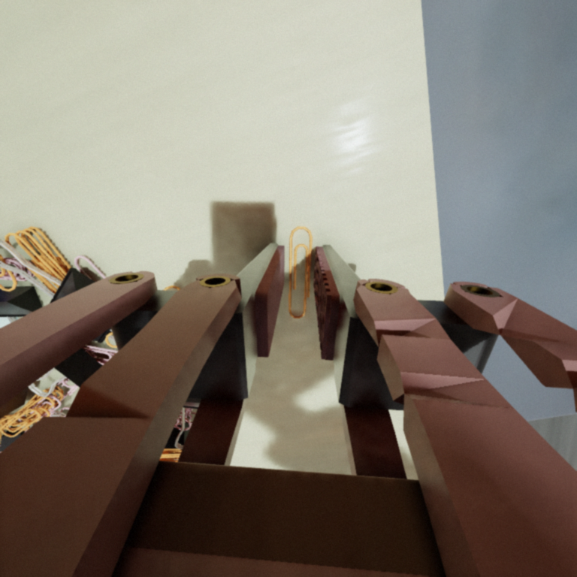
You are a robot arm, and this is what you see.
The black binder clip located at (70,285) sits 11 cm from the camera.
Along the camera's viewing axis, the orange paper clip located at (306,286) is 11 cm out.
The Euclidean distance from the black binder clip located at (70,285) to the surface at (83,499) measures 13 cm.
